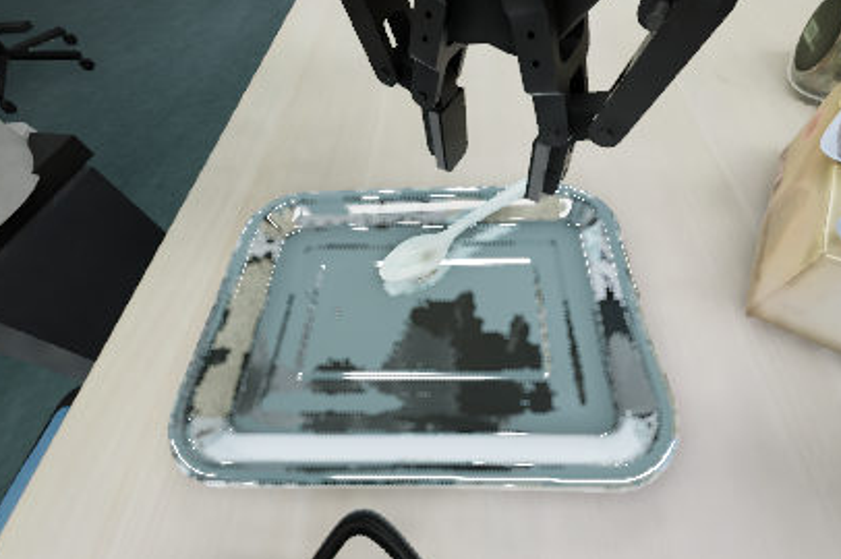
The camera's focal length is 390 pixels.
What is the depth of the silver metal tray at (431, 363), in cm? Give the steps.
Real span ≈ 25.6 cm
Edge pixels: (200, 333), (654, 339)
Span in the image = √((654 - 200)² + (339 - 333)²) = 454 px
Distance = focal length × real span / span in the image = 390 × 25.6 / 454 = 22.0 cm
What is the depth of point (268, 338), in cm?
24.1
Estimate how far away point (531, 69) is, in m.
0.126
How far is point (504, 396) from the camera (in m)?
0.213
